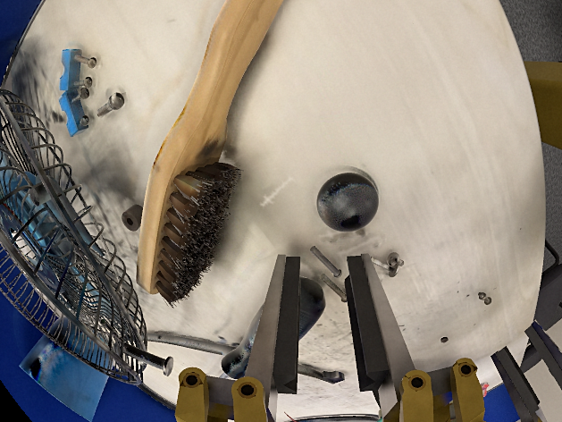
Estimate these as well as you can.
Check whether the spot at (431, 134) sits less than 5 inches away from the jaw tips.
Yes
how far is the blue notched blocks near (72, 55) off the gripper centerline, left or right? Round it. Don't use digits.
Left six inches
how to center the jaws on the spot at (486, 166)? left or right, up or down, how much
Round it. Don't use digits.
Right four inches; up two inches
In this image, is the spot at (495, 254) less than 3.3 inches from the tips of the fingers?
No
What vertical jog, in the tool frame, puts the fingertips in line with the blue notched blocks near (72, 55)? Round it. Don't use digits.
Up five inches
